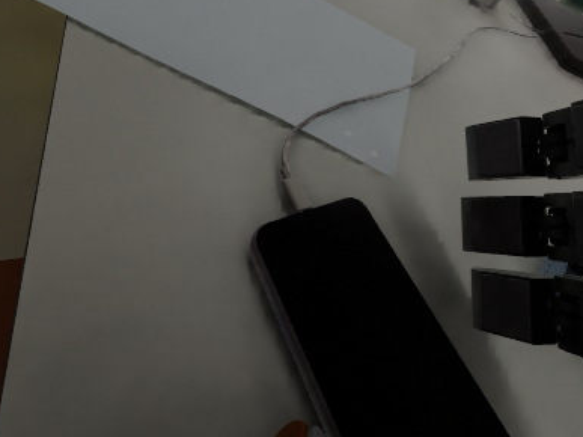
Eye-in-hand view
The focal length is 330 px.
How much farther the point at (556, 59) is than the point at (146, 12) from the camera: 236 mm.
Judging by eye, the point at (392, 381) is 146 mm from the camera.
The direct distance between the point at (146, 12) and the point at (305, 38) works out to 129 mm.
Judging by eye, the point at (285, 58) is 259 mm from the camera.
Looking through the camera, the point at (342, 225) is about 177 mm away.
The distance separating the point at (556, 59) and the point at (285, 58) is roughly 519 mm.
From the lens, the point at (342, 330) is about 151 mm away.
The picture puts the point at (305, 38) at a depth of 283 mm.
